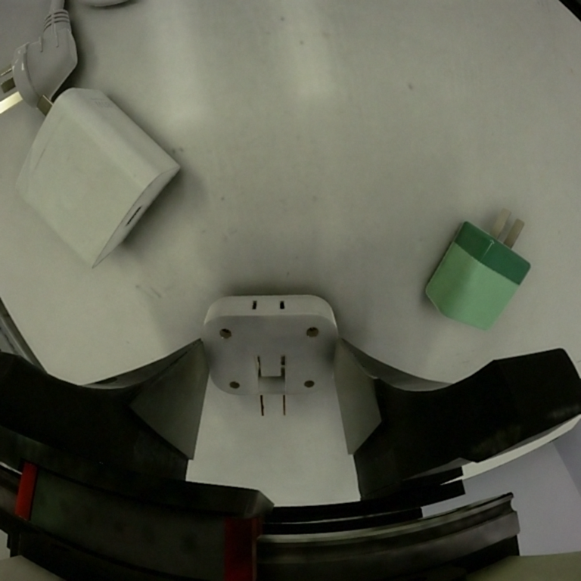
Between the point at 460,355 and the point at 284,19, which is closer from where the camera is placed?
the point at 284,19

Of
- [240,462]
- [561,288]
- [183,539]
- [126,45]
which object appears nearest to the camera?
[183,539]

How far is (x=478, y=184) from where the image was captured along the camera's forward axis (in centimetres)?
11.8

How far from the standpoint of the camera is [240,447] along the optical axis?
0.751 feet

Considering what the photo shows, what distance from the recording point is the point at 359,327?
0.161m

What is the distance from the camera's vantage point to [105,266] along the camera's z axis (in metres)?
0.136

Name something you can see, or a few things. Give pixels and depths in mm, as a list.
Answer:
- white charger plug (106, 152): 79 mm
- white power cord (46, 80): 67 mm
- green charger plug (473, 275): 115 mm
- white plug adapter (277, 329): 130 mm

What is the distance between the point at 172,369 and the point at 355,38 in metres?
0.148

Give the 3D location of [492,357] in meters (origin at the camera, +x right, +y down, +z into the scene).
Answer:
(0.154, 0.051, 0.183)

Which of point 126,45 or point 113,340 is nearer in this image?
point 126,45

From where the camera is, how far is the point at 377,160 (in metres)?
0.114

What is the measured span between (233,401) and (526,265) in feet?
0.654

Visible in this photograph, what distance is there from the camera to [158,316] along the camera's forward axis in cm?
15.4

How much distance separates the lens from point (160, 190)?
0.383ft

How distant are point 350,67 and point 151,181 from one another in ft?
0.295

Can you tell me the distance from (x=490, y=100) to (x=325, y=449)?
27.9cm

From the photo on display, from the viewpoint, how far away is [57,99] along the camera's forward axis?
6.6 cm

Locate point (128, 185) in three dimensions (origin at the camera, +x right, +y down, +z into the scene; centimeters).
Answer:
(-5.7, -3.7, 8.6)
